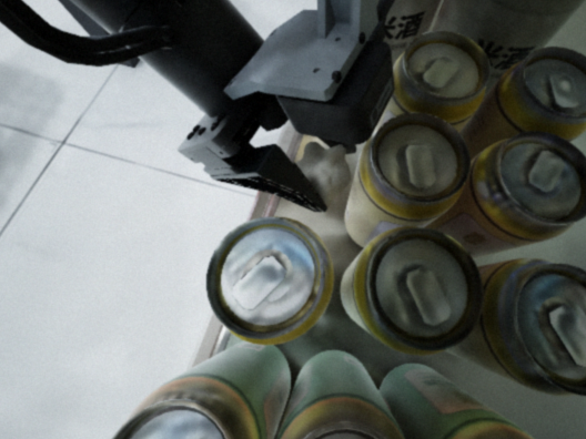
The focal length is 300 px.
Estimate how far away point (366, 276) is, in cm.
14.5
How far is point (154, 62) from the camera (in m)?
0.150
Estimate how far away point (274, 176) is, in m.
0.166
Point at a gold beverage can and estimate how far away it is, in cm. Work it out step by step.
Pixel: (555, 337)
Edge pixels: (527, 387), (574, 266)
Span in pixels = √((574 - 527)² + (387 - 266)²) = 130 px
Physical span ≈ 6.2 cm
Depth = focal length × physical span / span in pixels = 300 × 6.2 / 130 = 14.3 cm
